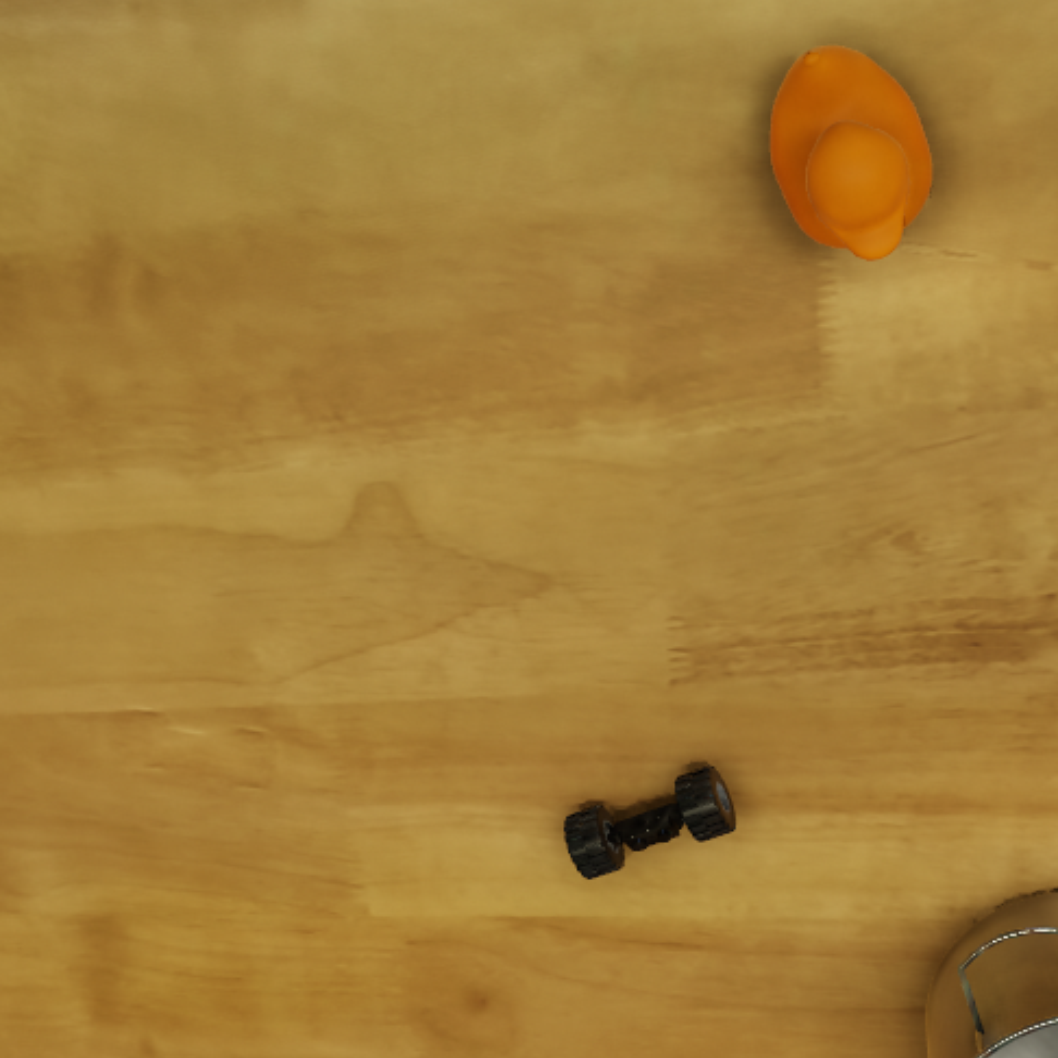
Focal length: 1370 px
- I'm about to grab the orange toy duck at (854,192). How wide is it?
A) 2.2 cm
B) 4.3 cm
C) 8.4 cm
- B
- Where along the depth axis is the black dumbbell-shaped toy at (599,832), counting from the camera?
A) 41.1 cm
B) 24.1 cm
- A
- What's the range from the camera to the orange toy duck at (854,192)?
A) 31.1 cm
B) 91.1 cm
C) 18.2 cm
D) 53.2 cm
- A
